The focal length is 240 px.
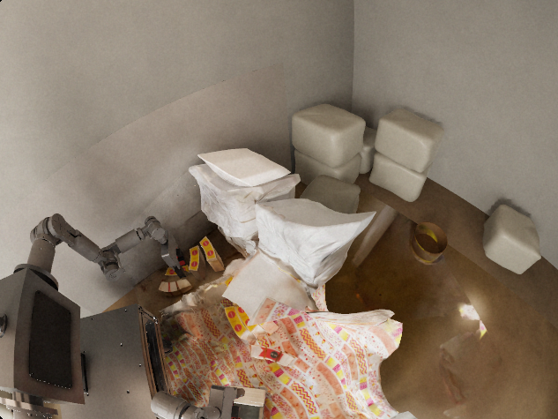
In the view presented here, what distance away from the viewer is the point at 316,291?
109.9cm

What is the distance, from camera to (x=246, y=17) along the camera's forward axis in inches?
36.30

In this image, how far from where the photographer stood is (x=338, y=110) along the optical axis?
1469 millimetres

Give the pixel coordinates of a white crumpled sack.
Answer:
(309, 228)

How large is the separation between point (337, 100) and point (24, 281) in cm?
210.9

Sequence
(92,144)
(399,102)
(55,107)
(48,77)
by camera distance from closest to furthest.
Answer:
1. (48,77)
2. (55,107)
3. (92,144)
4. (399,102)

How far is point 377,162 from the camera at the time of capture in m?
1.57

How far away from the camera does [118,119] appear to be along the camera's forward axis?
80.4 cm

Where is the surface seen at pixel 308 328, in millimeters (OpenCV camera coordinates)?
(141, 580, 1067)

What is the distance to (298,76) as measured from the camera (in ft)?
4.50

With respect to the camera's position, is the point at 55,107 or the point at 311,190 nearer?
the point at 55,107

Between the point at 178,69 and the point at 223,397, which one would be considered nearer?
the point at 223,397

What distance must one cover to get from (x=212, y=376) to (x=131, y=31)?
1.55 m

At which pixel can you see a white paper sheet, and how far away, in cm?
(276, 295), 103.4 cm

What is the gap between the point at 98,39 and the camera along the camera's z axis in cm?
55.8

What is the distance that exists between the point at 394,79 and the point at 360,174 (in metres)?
0.81

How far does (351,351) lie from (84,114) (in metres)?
1.50

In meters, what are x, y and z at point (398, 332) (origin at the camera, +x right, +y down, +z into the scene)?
(0.458, 0.476, 0.761)

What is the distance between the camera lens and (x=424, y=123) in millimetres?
1338
